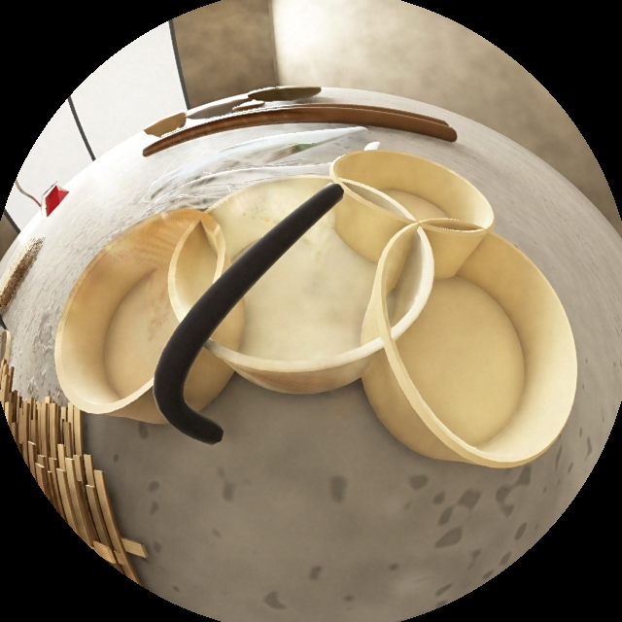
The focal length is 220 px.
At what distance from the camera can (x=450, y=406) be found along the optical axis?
11.7 cm

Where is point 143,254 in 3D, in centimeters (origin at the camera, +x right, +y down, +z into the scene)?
(-16.2, -5.5, 16.8)

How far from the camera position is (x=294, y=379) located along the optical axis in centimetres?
9.8

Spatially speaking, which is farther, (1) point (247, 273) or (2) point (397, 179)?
(2) point (397, 179)

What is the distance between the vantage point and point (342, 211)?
16.9cm

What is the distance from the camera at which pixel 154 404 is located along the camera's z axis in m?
0.09

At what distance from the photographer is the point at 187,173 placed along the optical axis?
260 millimetres

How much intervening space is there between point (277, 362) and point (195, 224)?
0.12m

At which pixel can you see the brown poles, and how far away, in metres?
(293,113), 0.447 metres

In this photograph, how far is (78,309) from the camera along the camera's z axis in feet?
0.39

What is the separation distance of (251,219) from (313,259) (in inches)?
2.62

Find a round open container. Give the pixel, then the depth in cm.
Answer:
(495, 349), 13.4 cm

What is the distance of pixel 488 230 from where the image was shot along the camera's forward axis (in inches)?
5.01

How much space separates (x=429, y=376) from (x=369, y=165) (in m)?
0.23

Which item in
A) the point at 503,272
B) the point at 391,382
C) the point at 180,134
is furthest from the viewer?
the point at 180,134

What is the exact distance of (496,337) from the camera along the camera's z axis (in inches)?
5.46

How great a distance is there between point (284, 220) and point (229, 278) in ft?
0.15

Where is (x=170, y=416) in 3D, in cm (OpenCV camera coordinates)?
(-6.0, 4.5, 7.5)

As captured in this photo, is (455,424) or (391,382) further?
(455,424)
